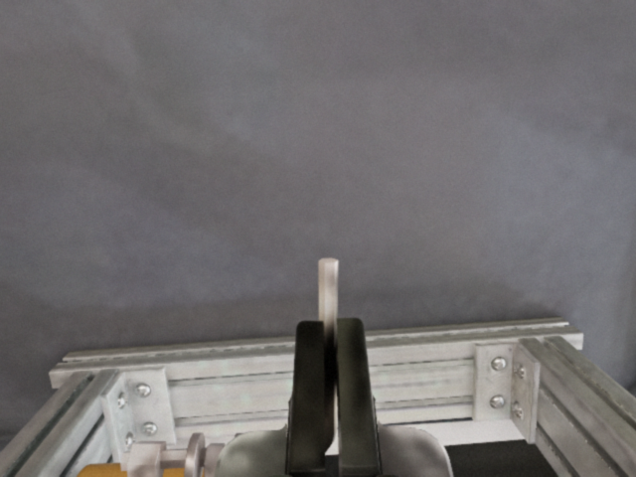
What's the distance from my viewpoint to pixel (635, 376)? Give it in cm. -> Estimated at 46.3 cm.
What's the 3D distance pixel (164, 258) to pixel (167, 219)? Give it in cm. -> Straight line: 3.7 cm.
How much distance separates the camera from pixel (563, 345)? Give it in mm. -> Roughly 387 mm from the viewpoint.
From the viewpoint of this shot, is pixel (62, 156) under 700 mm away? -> yes
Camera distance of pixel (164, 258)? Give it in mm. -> It's about 415 mm away.
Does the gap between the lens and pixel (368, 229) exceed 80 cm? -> no
